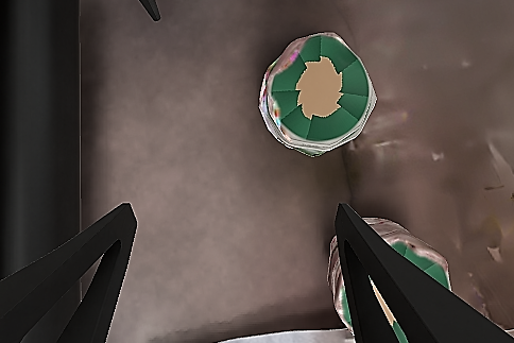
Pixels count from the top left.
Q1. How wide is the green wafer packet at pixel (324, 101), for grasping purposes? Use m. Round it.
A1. 0.08 m

